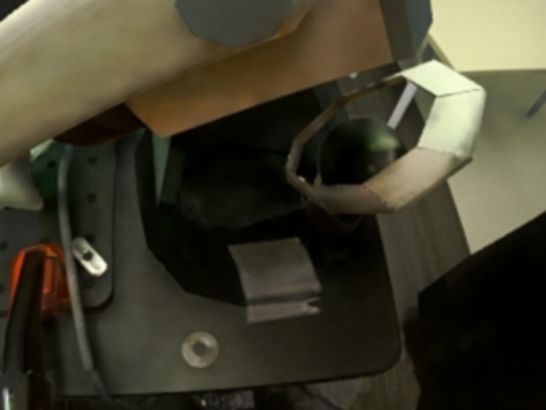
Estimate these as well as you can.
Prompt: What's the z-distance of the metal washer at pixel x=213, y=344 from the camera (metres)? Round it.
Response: 0.22 metres

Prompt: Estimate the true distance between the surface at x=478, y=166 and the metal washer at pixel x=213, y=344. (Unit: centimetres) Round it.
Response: 140 centimetres

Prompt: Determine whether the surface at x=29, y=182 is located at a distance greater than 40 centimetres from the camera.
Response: nope

